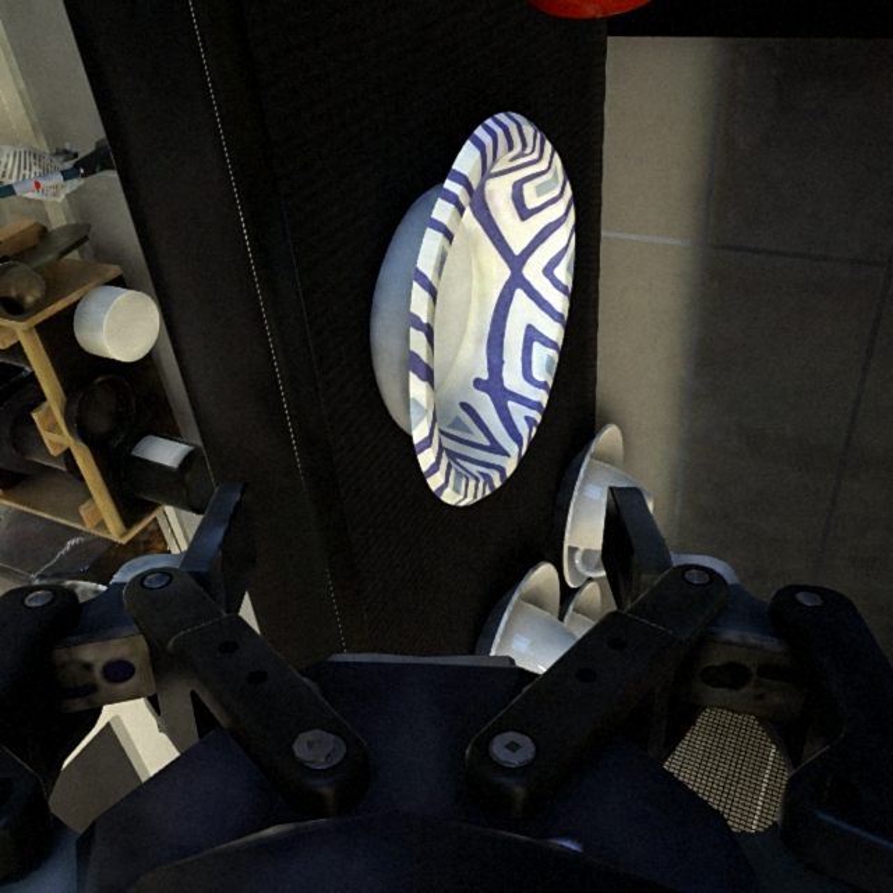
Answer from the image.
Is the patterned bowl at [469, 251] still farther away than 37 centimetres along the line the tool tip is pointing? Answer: No.
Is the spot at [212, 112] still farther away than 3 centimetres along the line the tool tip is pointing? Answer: Yes.
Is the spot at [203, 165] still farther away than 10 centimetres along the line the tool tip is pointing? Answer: No.
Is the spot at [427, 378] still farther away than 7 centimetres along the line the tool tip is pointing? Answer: Yes.
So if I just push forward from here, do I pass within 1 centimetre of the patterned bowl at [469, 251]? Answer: No.
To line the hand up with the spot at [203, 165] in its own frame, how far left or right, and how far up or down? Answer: Left 0.066 metres; up 0.072 metres.
